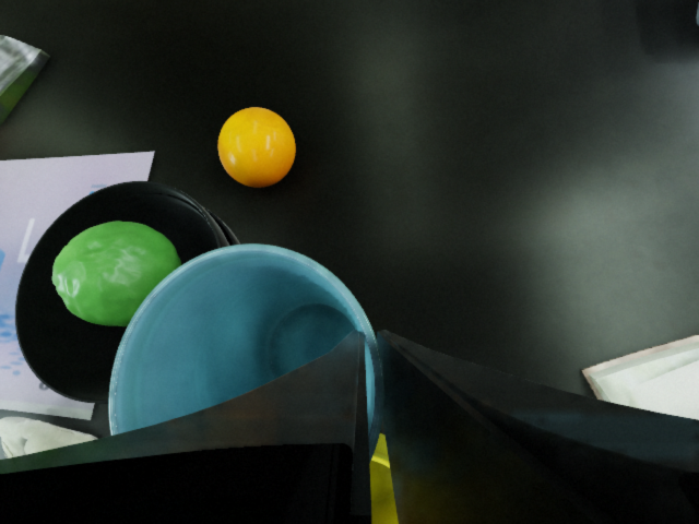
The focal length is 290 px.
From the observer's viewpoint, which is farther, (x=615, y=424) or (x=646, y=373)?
(x=646, y=373)

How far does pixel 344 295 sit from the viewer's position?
0.078 meters

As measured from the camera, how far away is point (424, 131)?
31.2cm

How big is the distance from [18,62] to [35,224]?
0.843ft

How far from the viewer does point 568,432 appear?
1.7cm

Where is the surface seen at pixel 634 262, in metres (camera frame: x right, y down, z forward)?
(0.249, 0.000, 0.254)

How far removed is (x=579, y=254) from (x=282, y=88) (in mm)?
364

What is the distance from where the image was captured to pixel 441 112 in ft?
1.030

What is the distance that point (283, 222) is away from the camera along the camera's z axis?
0.310m

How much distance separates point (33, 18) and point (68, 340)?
55.6cm

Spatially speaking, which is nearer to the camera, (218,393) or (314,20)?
(218,393)

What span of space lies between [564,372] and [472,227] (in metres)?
0.145

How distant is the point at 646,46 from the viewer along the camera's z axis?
299mm

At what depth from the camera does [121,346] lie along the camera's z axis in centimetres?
8.4

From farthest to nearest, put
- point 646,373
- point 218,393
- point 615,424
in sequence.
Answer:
point 646,373 → point 218,393 → point 615,424

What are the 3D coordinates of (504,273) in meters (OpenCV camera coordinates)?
(0.142, 0.011, 0.267)

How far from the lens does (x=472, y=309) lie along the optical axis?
0.864 feet
